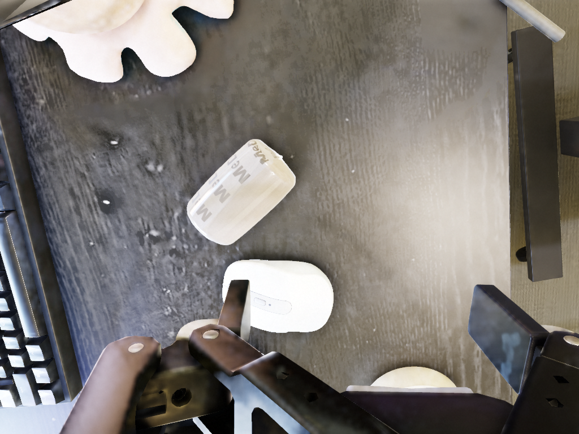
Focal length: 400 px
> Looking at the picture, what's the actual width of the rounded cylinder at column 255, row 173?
Approx. 5.0 cm.
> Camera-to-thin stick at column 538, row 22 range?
Approx. 28.9 cm.
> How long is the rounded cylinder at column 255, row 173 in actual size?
Approx. 8.5 cm.
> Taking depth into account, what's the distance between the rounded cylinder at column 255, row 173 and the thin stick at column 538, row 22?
Approx. 23.0 cm.
